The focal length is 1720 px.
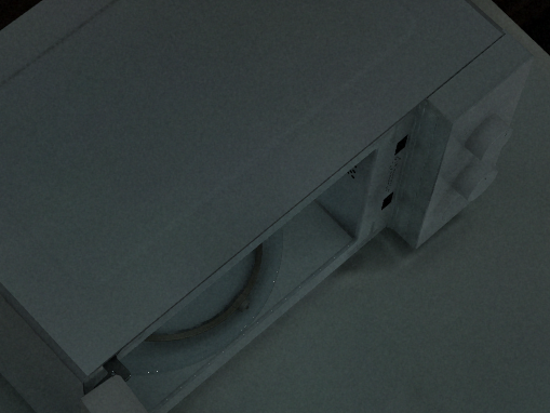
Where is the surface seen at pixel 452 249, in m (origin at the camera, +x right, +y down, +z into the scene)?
(0.163, 0.039, 1.583)

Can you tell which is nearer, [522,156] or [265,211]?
[265,211]

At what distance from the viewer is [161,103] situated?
1338mm

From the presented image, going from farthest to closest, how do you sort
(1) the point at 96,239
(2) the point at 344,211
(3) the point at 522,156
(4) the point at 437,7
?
1. (3) the point at 522,156
2. (2) the point at 344,211
3. (4) the point at 437,7
4. (1) the point at 96,239

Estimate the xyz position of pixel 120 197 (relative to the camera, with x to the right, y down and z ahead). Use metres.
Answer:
(-0.117, -0.007, 1.301)

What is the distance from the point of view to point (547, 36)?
8.397 ft

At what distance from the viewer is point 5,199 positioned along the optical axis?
1.29 m

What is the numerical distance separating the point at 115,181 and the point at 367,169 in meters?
0.22

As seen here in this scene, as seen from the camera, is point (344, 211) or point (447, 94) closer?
point (447, 94)

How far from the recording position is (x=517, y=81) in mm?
1395

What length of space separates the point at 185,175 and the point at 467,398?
371 millimetres

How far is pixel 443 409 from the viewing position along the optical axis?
1515mm

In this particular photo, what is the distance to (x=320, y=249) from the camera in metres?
1.52

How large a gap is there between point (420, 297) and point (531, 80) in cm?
25.8

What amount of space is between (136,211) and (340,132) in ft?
0.56

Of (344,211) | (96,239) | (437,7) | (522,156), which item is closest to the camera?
(96,239)

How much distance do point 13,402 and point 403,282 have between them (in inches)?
14.40

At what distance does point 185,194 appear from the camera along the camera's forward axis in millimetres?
1304

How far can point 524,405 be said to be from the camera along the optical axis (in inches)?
59.84

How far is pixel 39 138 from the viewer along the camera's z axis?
51.91 inches

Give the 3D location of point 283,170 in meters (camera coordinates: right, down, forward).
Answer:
(0.007, -0.028, 1.318)

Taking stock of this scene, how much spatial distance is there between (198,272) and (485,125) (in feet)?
0.94

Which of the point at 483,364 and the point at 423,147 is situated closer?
the point at 423,147
